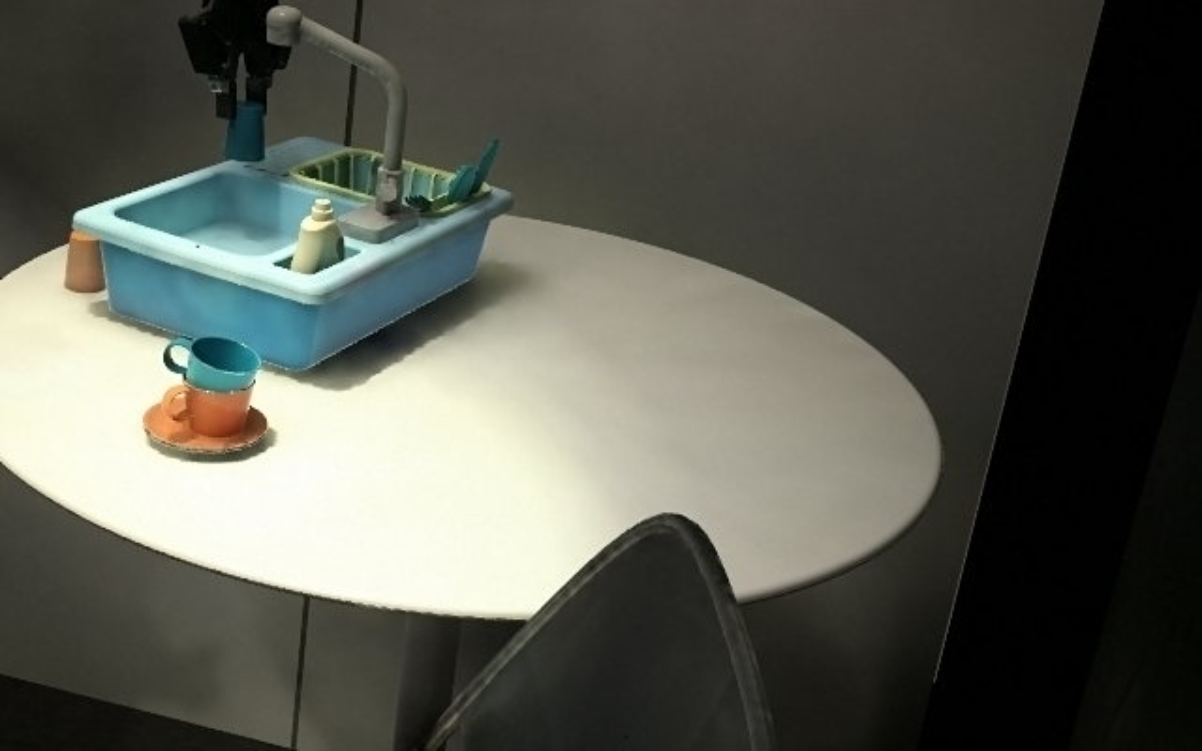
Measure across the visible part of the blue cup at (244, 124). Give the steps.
Real span ≈ 5.8 cm
Edge pixels: (244, 101), (244, 160)
Apparent span = 160 - 101 = 59 px
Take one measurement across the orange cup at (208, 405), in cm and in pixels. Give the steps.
Real span ≈ 6.9 cm
Edge pixels: (161, 402), (247, 409)
Apparent span = √((247 - 161)² + (409 - 402)²) = 86 px
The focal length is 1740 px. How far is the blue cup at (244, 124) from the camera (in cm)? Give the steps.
Depth = focal length · real span / apparent span = 1740 · 5.8 / 59 = 171.1 cm
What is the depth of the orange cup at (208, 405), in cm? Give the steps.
Depth = focal length · real span / apparent span = 1740 · 6.9 / 86 = 139.6 cm
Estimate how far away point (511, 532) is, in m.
1.35
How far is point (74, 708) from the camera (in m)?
2.85
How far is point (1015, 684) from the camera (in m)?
2.52
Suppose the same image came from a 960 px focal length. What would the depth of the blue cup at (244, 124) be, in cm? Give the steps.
Depth = focal length · real span / apparent span = 960 · 5.8 / 59 = 94.4 cm
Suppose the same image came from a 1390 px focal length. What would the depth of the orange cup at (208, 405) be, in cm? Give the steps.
Depth = focal length · real span / apparent span = 1390 · 6.9 / 86 = 111.5 cm
